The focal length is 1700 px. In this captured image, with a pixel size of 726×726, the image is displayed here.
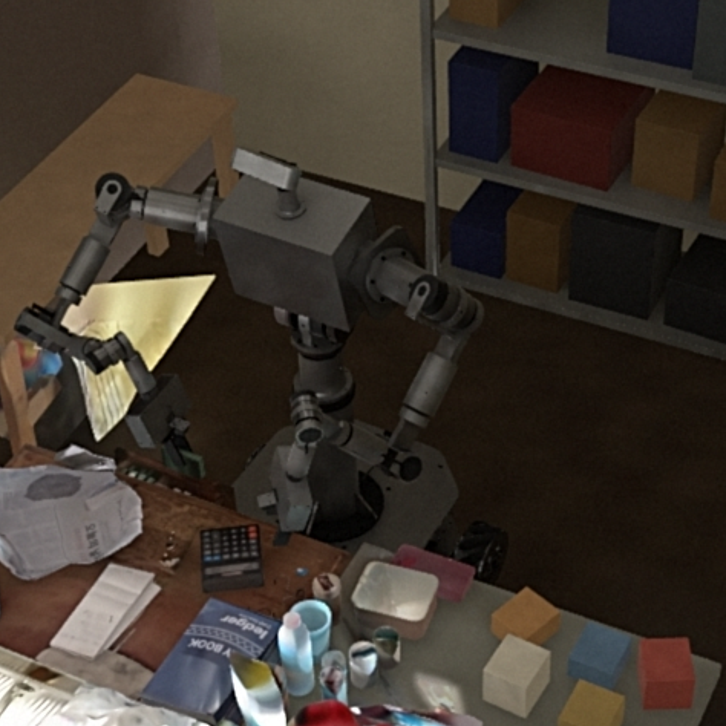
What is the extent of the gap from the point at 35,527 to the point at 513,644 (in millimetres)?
1067

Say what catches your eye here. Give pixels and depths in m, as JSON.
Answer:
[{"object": "crumpled newspaper", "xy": [13, 501], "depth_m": 3.625}, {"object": "plain box", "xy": [599, 642], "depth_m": 3.202}]

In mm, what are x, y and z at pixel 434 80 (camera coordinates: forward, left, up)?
(4701, -196, 778)

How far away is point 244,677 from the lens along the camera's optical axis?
2.96 metres

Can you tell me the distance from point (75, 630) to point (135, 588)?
0.498 feet

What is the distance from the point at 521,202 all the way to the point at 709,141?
0.61 m

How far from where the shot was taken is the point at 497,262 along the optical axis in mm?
5077

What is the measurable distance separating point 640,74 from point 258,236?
54.29 inches

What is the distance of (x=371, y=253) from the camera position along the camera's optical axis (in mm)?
3433

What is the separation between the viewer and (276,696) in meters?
2.97

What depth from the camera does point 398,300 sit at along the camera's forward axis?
341.5cm

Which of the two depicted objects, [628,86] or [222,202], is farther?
[628,86]

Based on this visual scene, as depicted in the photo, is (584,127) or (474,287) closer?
(584,127)

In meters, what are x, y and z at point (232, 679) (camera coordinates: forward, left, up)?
(3.144, 0.243, -0.586)

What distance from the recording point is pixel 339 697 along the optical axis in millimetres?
3129

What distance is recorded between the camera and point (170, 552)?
11.491 feet

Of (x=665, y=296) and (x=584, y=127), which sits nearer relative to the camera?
(x=584, y=127)

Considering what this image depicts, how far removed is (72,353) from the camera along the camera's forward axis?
357.5cm
